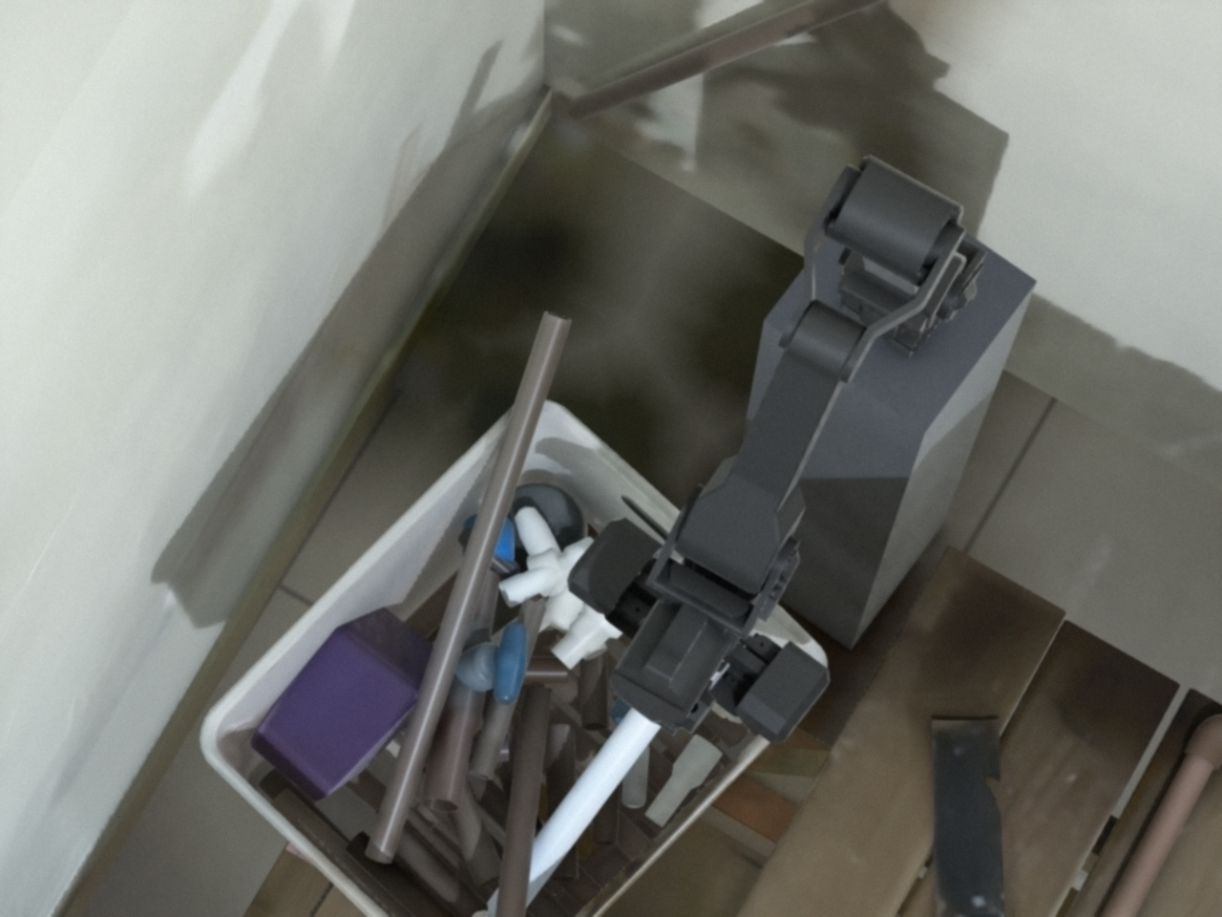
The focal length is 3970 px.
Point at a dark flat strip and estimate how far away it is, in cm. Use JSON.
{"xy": [980, 880], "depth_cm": 271.0}
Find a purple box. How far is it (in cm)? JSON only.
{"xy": [361, 686], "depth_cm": 286.1}
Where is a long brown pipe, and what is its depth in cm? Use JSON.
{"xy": [451, 643], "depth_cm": 284.1}
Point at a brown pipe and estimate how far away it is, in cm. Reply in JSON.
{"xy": [527, 784], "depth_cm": 284.7}
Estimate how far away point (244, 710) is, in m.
2.821
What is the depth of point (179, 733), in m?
3.397
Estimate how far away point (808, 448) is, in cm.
248.6
